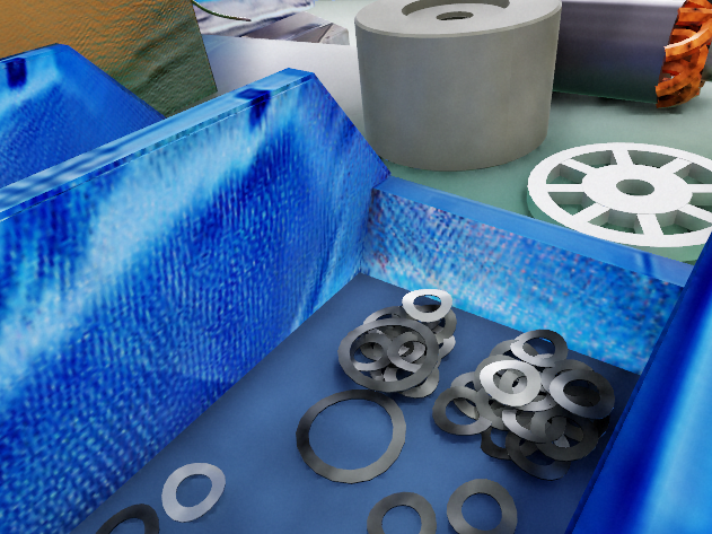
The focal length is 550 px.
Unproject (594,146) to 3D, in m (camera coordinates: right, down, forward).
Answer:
(0.098, -0.050, 0.227)

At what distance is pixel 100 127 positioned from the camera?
20.3 centimetres

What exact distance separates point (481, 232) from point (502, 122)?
9.0cm

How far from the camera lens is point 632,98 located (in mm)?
265

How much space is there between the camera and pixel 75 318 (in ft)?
0.335

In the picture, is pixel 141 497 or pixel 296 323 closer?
pixel 141 497

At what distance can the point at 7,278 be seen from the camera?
3.53 inches

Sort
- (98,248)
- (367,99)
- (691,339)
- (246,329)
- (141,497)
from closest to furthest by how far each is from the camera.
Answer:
(691,339) → (98,248) → (141,497) → (246,329) → (367,99)

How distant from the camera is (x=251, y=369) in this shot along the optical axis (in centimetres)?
15.0

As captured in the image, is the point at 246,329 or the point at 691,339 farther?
the point at 246,329

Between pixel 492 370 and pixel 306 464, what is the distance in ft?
0.161

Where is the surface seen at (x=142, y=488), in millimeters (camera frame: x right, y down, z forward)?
(-48, 50, 124)

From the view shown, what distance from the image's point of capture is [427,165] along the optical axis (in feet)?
0.770

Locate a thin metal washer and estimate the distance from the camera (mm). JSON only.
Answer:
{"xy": [490, 386], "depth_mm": 129}

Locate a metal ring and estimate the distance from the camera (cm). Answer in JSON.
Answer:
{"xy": [395, 452], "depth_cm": 12.4}

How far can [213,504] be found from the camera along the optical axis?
117 mm

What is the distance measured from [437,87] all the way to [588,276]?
10.8cm

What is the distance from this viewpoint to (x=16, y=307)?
0.304ft

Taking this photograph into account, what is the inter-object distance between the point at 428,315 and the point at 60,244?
0.302 ft
